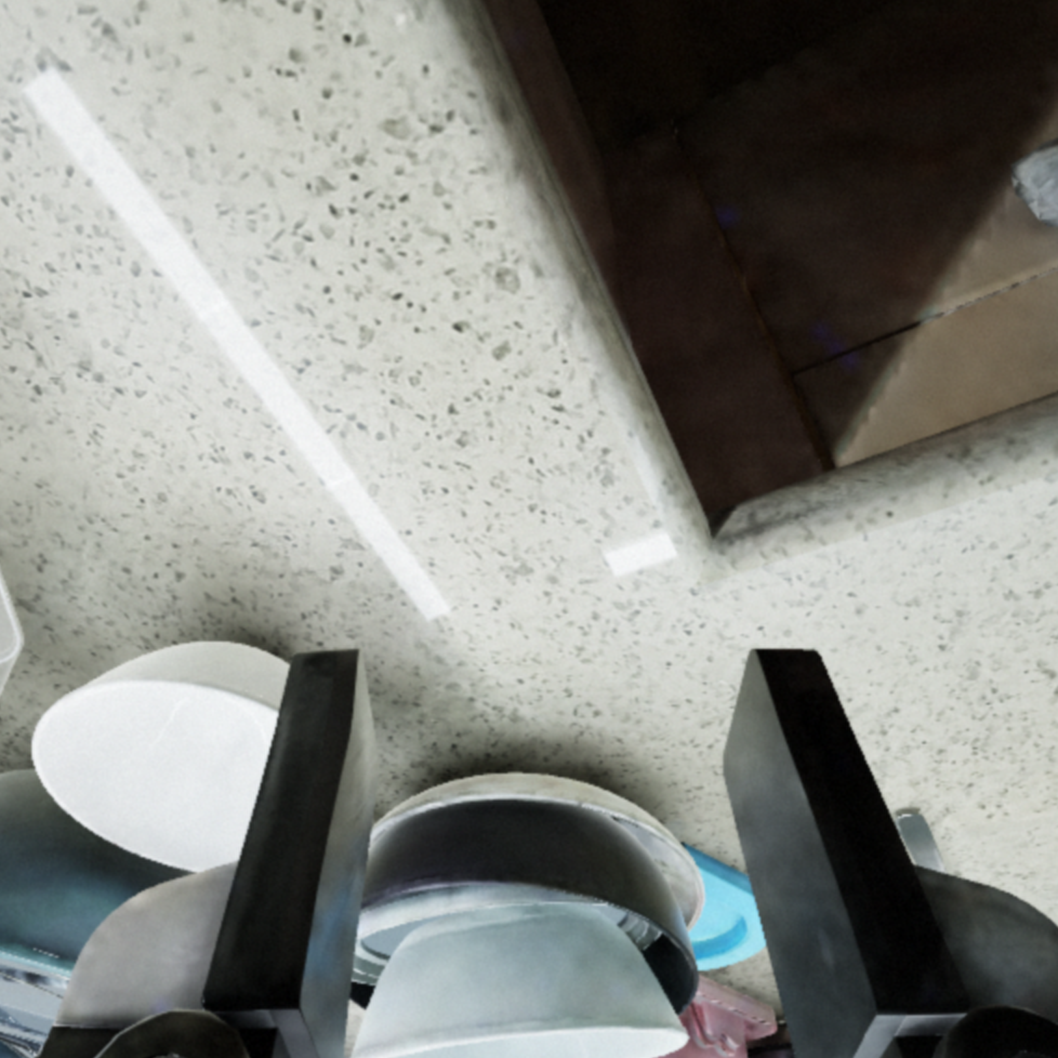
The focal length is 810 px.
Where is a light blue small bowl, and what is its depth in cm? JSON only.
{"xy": [501, 978], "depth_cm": 31.5}
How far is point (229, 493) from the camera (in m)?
0.297
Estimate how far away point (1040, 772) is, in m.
0.364
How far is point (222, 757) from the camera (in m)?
0.367
